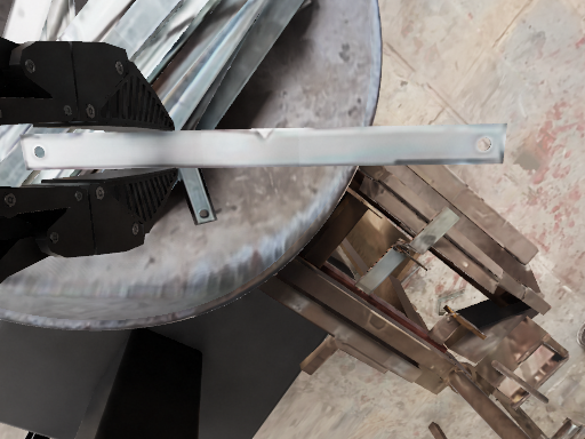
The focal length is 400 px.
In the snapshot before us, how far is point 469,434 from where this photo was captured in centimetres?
149.4

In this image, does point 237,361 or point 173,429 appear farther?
point 237,361

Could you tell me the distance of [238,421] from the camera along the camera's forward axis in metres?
0.87

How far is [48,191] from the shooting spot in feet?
0.36

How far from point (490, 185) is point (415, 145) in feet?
3.67

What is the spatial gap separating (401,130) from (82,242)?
0.462ft

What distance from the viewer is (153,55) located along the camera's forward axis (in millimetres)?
243

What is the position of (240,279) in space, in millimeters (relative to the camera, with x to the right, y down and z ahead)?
(-38, 44, 293)

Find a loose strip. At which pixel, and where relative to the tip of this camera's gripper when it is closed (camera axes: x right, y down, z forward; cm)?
(179, 41), offset (0.3, -7.5, 4.4)

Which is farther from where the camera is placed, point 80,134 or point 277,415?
point 277,415

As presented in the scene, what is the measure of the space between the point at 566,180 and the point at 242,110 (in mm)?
1253

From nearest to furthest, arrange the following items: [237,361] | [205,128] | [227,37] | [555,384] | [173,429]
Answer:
[227,37] < [205,128] < [173,429] < [237,361] < [555,384]

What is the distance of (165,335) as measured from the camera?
77.2cm

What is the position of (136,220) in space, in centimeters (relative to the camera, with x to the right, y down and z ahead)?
(-6.4, 0.0, 16.2)

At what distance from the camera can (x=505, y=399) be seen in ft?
1.48

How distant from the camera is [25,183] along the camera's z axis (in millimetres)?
262

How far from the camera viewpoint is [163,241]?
0.32 metres

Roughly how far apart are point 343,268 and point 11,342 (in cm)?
63.0
